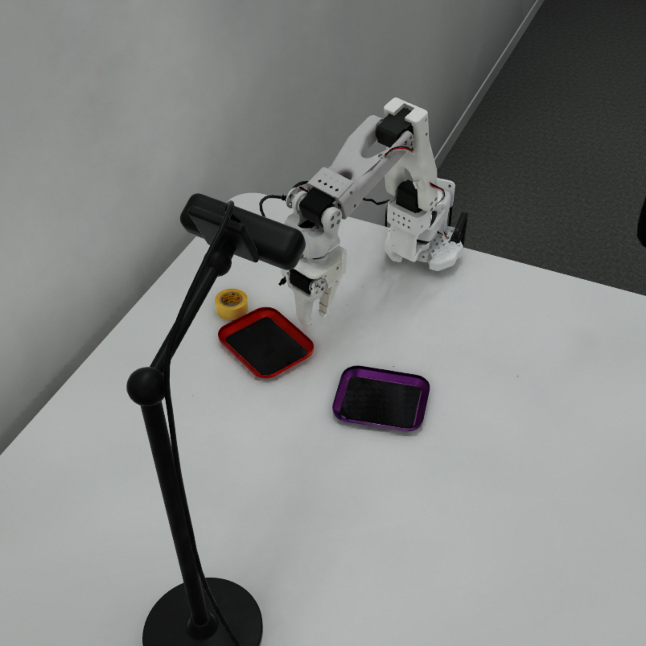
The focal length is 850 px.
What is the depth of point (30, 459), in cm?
92.6
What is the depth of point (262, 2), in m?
1.291
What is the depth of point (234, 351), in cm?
105.2
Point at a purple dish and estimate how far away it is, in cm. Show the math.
Pixel: (356, 405)
Opposite edges: (336, 390), (426, 405)
Span in pixels = sqrt((426 - 336)**2 + (405 - 390)**2) = 91 px
Actual span ~ 10.8 cm
Depth = focal length * actual span / span in pixels = 850 * 10.8 / 91 = 100.9 cm
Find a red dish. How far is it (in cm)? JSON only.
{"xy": [251, 332], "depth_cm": 107.9}
